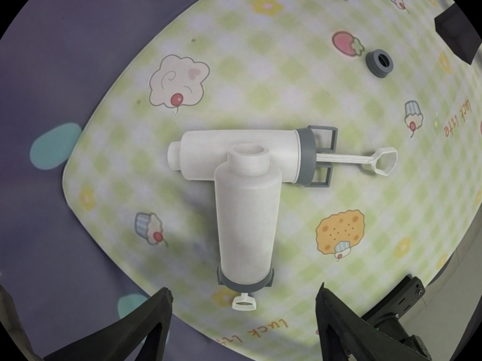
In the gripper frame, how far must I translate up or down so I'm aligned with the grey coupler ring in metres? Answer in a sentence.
In the gripper's frame, the grey coupler ring sits relative to its pointing line, up or down, at 0.161 metres up.
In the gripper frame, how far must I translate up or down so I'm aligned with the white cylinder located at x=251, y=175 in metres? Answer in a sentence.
In the gripper's frame, the white cylinder located at x=251, y=175 sits relative to its pointing line, up or down, at 0.054 metres up.
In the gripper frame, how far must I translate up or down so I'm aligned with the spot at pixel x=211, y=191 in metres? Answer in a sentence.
In the gripper's frame, the spot at pixel x=211, y=191 sits relative to its pointing line, up or down, at 0.011 metres up.
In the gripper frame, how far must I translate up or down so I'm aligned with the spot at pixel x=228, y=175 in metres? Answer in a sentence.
In the gripper's frame, the spot at pixel x=228, y=175 sits relative to its pointing line, up or down, at 0.052 metres up.
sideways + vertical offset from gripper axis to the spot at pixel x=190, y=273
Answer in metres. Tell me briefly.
Go 0.069 metres to the left and 0.094 metres down.
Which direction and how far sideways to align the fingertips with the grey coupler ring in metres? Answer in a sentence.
For the fingers to line up with the grey coupler ring, the hand should shift 0.141 metres to the right.
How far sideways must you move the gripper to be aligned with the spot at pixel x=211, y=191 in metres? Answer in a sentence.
Seen from the wrist camera, the spot at pixel x=211, y=191 is offset from the fingertips by 0.037 metres to the left.
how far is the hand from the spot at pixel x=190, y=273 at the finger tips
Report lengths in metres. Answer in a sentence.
The spot at pixel x=190, y=273 is located 0.153 metres from the end effector's fingertips.
